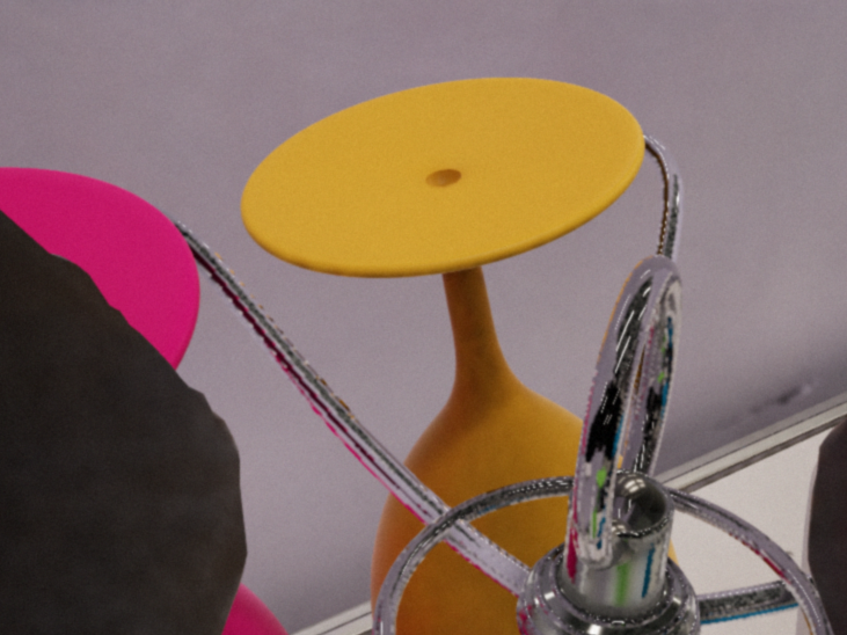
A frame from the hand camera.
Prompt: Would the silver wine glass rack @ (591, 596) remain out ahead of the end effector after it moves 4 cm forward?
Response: no

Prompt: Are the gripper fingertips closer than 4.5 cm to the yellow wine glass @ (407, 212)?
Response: no

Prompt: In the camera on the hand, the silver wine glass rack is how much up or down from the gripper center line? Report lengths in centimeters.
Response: down 3.3

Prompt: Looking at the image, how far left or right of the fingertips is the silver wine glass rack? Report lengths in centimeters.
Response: right 0.8

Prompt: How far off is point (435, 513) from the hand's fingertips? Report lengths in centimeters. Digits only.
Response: 6.1

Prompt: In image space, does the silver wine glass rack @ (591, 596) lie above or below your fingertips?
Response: below

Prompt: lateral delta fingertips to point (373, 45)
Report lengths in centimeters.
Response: left 5.3

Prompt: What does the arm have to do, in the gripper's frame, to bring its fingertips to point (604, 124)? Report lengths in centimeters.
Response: right 1.8 / up 0.3 / forward 12.1

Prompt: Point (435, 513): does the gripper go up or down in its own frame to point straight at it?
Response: down

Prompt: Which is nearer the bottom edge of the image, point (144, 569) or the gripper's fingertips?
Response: point (144, 569)

